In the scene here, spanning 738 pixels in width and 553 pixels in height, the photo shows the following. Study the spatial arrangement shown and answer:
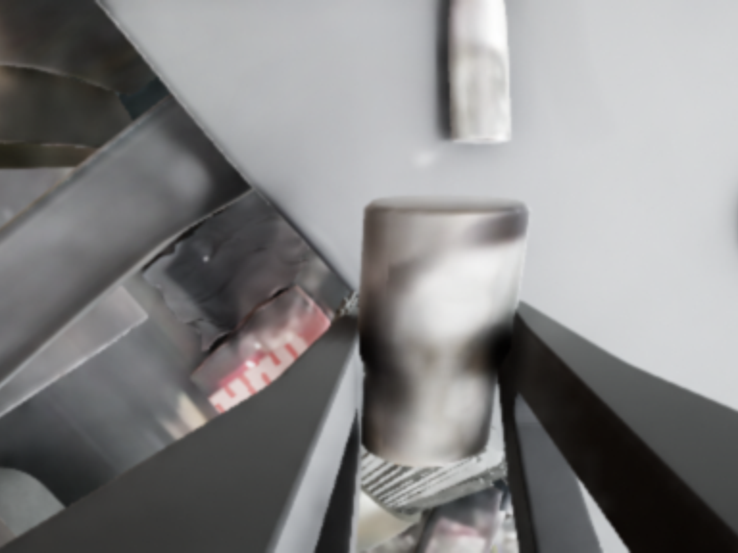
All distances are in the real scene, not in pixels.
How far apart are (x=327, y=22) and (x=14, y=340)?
15.9 centimetres

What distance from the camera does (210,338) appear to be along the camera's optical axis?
69.5cm

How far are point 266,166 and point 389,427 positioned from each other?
4.23 inches

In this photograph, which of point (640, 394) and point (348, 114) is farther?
point (348, 114)

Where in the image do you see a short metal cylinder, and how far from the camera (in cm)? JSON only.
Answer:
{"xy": [429, 409], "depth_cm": 9.6}

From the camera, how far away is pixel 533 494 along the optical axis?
0.298 ft

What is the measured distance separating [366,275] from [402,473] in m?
0.062

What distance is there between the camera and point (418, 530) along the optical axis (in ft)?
2.439

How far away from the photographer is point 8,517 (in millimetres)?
616

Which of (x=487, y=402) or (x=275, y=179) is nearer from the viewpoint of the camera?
(x=487, y=402)

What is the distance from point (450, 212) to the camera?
85mm

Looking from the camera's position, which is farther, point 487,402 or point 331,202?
point 331,202

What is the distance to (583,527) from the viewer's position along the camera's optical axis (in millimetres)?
88

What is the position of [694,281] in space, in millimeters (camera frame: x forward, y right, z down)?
(197, 89, 1)

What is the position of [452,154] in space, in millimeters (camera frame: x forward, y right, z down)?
(190, 22, -32)

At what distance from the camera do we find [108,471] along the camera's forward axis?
2.411ft

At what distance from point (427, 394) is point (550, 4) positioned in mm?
130

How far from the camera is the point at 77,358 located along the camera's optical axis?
0.515 meters
